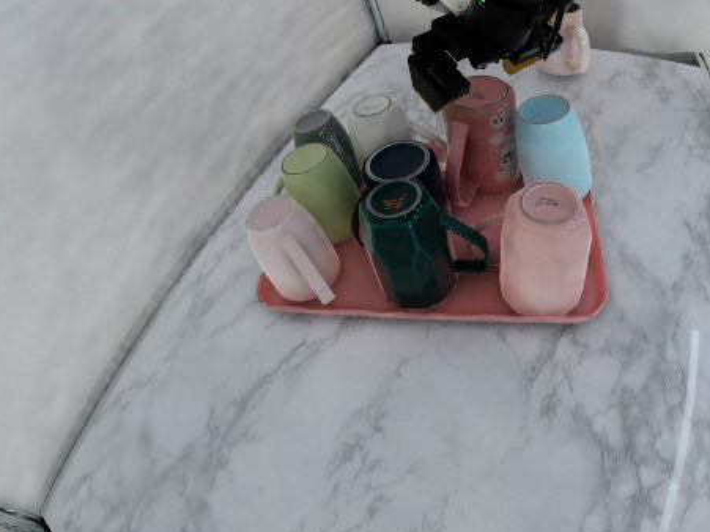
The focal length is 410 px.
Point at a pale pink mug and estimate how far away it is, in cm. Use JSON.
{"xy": [277, 227], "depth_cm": 38.0}
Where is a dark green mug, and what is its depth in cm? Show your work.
Pixel: (432, 268)
Edge pixels: (373, 267), (450, 215)
Size in the image = sqrt((450 - 373)^2 + (267 - 215)^2) = 93 px
Actual size ≈ 8.3 cm
Depth = focal length * actual size / size in the image = 410 * 8.3 / 93 = 36.6 cm
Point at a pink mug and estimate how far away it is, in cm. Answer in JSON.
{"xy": [536, 224], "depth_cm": 28.1}
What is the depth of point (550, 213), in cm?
28.5
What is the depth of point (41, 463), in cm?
40.1
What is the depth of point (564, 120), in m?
0.341
